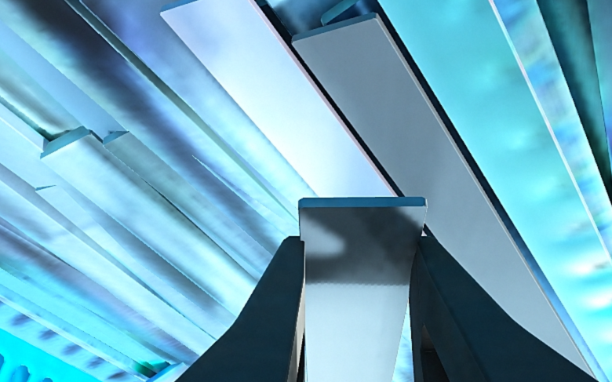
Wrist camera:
Camera distance of the long flat strip @ column 499, row 121? No need to be exact.
about 16 cm
Which is nearer to the camera, would you say: pixel column 48, row 131 or pixel column 325, row 249?
pixel column 325, row 249
Depth check: is pixel column 397, row 160 in front of pixel column 602, row 368 from the camera's point of view? Return a boolean.
true
Checking: how far is pixel column 442, row 380 from my camera right now? No need to be exact.
about 12 cm
From this vantage point, how far off is pixel column 307, row 38? No need to be exact.
about 14 cm
Along the viewing direction, how far away is pixel column 578, row 254? No need to be exact.
about 20 cm
Measure how far pixel column 578, row 254 and the long flat strip @ column 499, row 121 are from each other. No need to be exact.
about 6 cm
